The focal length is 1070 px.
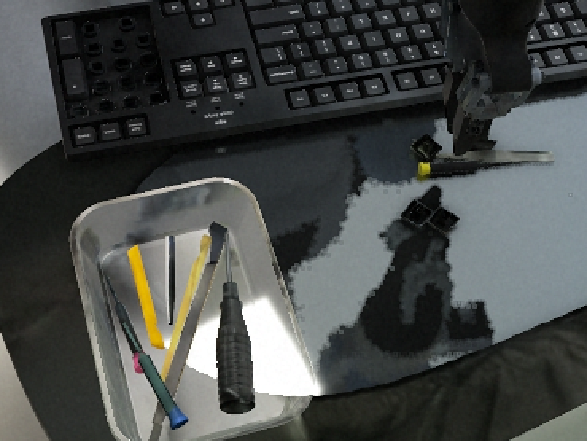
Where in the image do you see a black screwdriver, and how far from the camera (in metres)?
[236, 371], 0.639 metres

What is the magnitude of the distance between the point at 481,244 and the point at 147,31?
0.295 m

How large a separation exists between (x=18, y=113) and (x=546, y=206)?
0.515 m

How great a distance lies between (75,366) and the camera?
66.2cm

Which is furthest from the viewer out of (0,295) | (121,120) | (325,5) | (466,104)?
(325,5)

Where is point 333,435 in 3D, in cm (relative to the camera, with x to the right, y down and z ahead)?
(2.4, 12.9, 64.9)

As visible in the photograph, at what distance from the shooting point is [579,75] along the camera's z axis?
0.805 meters

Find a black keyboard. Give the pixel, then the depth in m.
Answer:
(253, 75), 0.777 m

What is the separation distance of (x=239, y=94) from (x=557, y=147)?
233 mm

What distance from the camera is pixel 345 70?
0.785m

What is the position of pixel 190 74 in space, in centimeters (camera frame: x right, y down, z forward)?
(-7.5, -10.6, 77.6)

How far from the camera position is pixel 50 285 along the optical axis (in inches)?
27.21

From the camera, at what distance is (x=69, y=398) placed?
0.651 meters

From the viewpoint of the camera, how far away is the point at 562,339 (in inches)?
27.24

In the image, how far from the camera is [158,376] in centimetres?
64.3

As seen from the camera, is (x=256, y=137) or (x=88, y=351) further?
(x=256, y=137)

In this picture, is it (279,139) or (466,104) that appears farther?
(279,139)

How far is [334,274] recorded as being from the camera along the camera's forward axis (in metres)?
0.713

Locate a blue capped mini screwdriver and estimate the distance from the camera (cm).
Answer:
(153, 376), 64.1 cm

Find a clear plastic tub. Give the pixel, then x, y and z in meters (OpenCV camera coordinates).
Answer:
[280, 387], at (-0.008, 0.102, 0.658)

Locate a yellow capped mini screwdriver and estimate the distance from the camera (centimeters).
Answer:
(455, 166), 75.8 centimeters

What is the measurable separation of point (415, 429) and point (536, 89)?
29.2 centimetres
